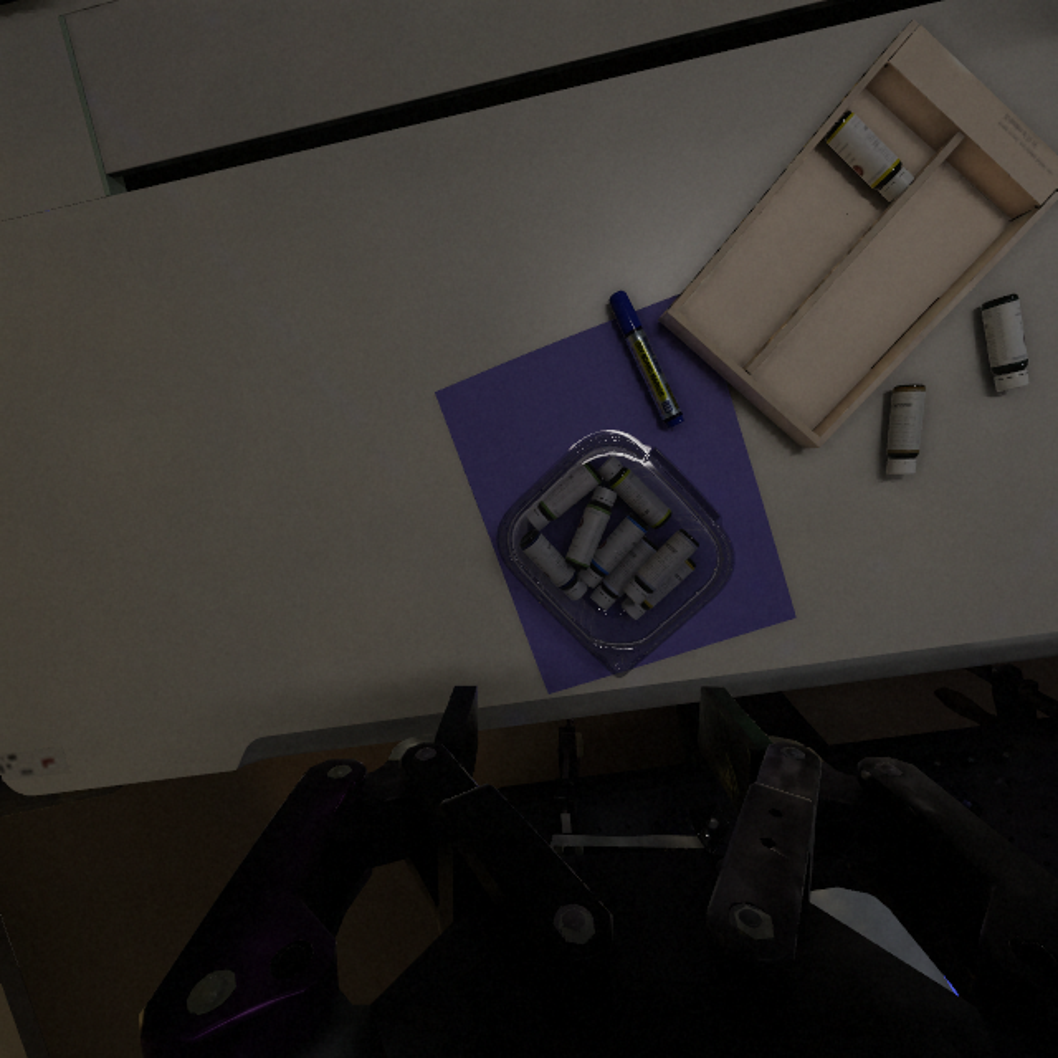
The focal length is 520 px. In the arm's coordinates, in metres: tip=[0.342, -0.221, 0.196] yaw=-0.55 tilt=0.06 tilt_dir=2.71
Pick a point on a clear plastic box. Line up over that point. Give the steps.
Clear plastic box: pixel (648, 554)
Where the gripper would land: (571, 550)
Gap right in the picture ≈ 0.066 m
Gap up in the picture ≈ -0.003 m
Picture right, in the arm's axes = (cos(yaw), sin(yaw)) = (cos(-0.55), sin(-0.55)) = (0.853, -0.523)
Picture up, in the arm's axes = (-sin(yaw), cos(yaw)) = (0.523, 0.853)
Move = gap right * picture right + gap up * picture up = 0.066 * (0.853, -0.523) + (-0.003) * (0.523, 0.853) = (0.055, -0.037) m
Target = tip + move = (0.342, -0.221) + (0.055, -0.037) = (0.397, -0.258) m
Length of the move = sqrt(0.055^2 + (-0.037)^2) = 0.066 m
Lined up before moving (within 0.02 m)? 0.066 >= 0.02, so no
